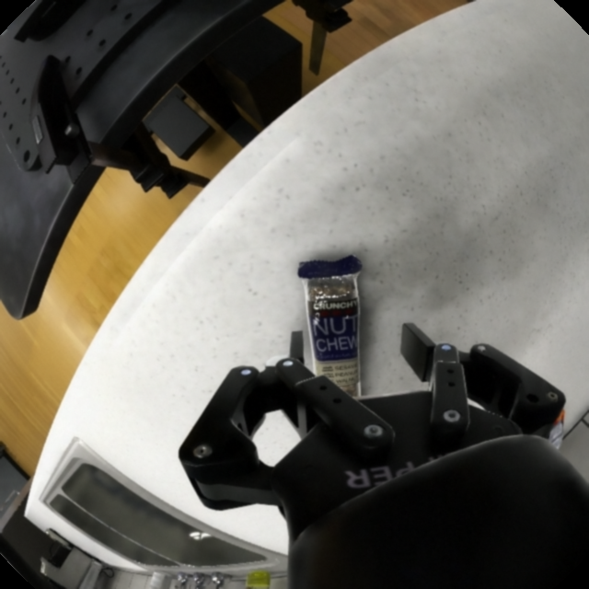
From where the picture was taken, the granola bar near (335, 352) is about 18.1 cm away.
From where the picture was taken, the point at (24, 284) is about 15.9 cm away.
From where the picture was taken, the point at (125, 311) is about 19.7 cm away.
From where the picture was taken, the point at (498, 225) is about 16.9 cm away.
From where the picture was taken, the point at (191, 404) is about 22.4 cm away.
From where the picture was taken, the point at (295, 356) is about 12.8 cm away.
